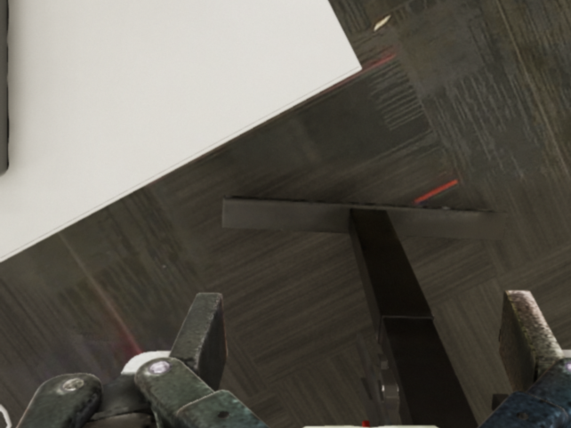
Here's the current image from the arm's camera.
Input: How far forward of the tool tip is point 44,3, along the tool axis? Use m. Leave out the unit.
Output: 0.136
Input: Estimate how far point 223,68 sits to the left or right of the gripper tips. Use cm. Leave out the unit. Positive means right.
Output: -6.6
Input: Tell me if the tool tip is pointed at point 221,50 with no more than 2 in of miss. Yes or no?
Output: No.
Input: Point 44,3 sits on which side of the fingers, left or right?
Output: left
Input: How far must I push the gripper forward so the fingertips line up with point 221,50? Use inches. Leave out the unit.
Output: 5.6
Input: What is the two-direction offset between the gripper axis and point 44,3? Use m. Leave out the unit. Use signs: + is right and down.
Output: -0.148, -0.088
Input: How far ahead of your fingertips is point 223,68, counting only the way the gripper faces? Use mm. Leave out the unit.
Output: 142
